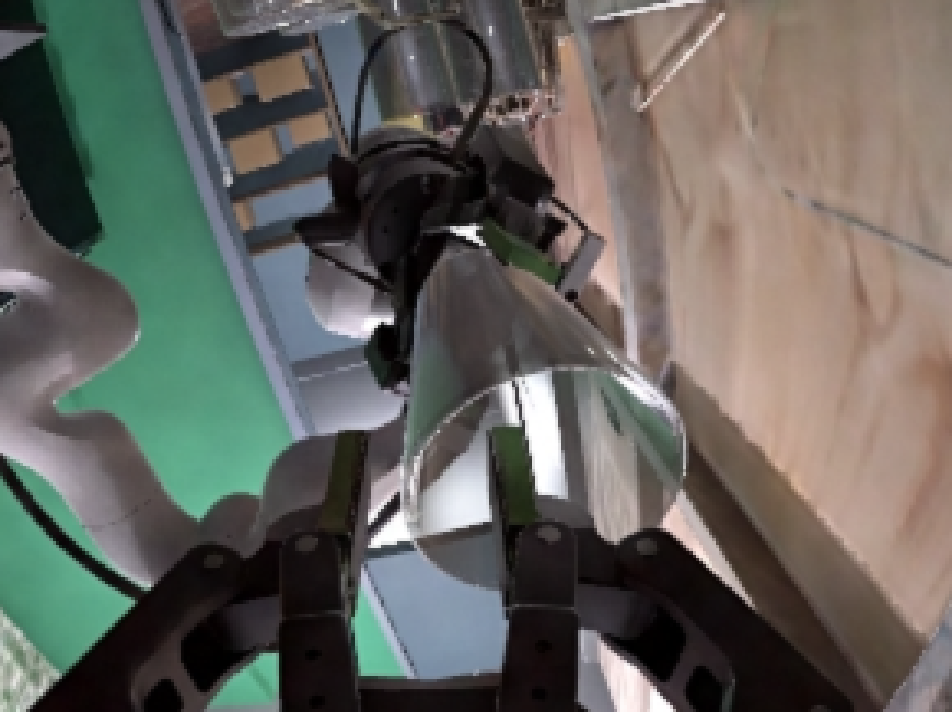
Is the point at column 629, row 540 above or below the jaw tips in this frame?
Below.
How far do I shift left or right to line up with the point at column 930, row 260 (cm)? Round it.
33 cm right.
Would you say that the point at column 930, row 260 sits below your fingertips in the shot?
No.
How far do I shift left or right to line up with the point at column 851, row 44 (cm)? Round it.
29 cm right.
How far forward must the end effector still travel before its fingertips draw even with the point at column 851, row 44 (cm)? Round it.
22 cm.
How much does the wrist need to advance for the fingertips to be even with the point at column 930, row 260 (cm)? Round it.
15 cm.
